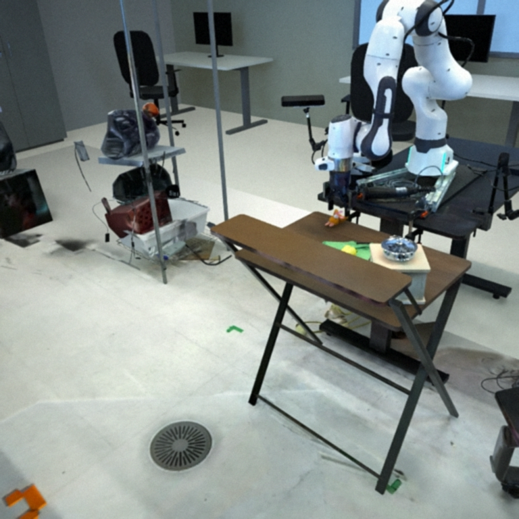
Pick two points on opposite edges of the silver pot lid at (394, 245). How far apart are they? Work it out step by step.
True size ≈ 9.7 cm
Edges: (381, 245), (417, 245)
Size in the image = 417 − 381 = 36 px
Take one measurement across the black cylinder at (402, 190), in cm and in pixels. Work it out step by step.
True size ≈ 26.6 cm
Edges: (362, 193), (435, 188)
Size in the image = √((435 − 362)² + (193 − 188)²) = 73 px
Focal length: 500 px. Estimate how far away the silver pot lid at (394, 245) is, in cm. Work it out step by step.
Depth = focal length × true size ÷ size in the image = 500 × 9.7 ÷ 36 = 134.7 cm
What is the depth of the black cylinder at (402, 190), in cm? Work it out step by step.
Depth = focal length × true size ÷ size in the image = 500 × 26.6 ÷ 73 = 182.2 cm
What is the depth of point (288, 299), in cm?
196.7
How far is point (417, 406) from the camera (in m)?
2.009
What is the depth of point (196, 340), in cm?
243.6
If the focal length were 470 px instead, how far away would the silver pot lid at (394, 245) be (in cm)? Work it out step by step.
Depth = focal length × true size ÷ size in the image = 470 × 9.7 ÷ 36 = 126.6 cm
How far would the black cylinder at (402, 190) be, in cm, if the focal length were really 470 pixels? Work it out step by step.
Depth = focal length × true size ÷ size in the image = 470 × 26.6 ÷ 73 = 171.3 cm
